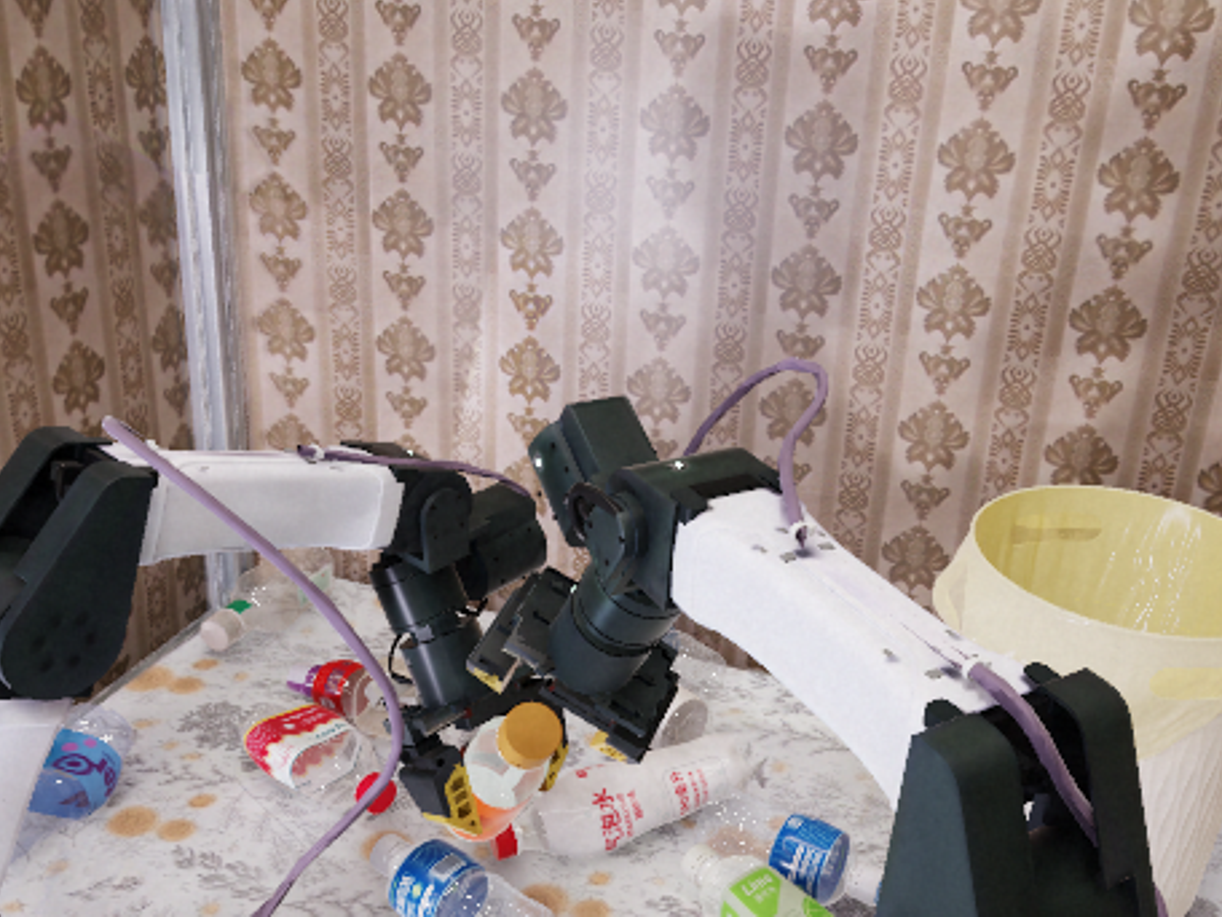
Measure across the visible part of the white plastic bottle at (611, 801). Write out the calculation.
Real size ≈ 21.4 cm
Edge pixels: (517, 844), (741, 744)
Apparent size = √((741 − 517)² + (844 − 744)²) = 245 px
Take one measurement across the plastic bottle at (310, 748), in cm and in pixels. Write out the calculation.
Real size ≈ 8.2 cm
Edge pixels: (289, 786), (332, 711)
Apparent size = √((332 − 289)² + (786 − 711)²) = 86 px
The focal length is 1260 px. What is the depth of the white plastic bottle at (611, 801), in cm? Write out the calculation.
Depth = focal length × real size / apparent size = 1260 × 21.4 / 245 = 110.1 cm
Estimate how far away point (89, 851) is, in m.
1.027
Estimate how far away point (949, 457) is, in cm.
123.4
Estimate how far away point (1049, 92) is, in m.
1.093
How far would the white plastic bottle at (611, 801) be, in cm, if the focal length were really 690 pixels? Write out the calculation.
Depth = focal length × real size / apparent size = 690 × 21.4 / 245 = 60.3 cm
